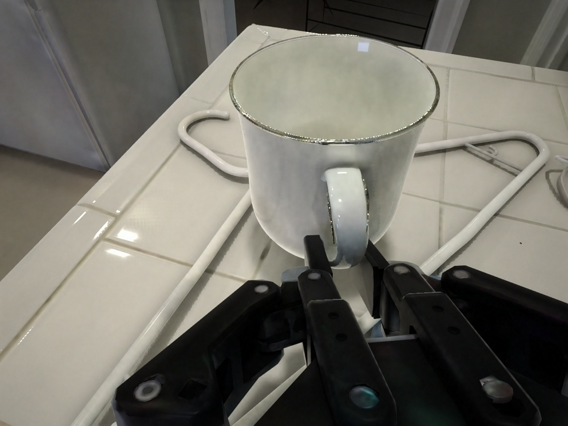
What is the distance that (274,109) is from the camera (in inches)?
8.07

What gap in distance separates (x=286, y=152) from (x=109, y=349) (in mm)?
150

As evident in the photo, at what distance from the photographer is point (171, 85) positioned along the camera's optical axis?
1764 mm

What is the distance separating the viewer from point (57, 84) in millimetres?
1219

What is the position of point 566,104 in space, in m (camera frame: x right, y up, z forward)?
(0.284, 0.109, 0.370)

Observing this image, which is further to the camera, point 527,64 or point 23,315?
point 527,64

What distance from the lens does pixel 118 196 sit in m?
0.279

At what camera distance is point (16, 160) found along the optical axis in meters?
1.698

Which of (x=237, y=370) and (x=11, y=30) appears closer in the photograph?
(x=237, y=370)

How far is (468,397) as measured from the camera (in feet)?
0.228

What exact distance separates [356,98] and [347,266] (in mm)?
108

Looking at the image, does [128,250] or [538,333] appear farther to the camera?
[128,250]

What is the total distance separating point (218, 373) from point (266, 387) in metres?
0.096

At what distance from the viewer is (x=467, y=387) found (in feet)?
0.234

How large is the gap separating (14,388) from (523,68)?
0.531 m

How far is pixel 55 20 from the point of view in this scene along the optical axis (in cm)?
112.7

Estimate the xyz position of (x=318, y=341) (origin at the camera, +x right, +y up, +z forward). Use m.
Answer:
(0.008, -0.031, 0.087)

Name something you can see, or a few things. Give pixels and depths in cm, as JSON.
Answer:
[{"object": "white clothing hanger", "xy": [100, 394], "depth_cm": 16.4}, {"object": "white mug", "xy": [318, 114], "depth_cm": 21.9}]
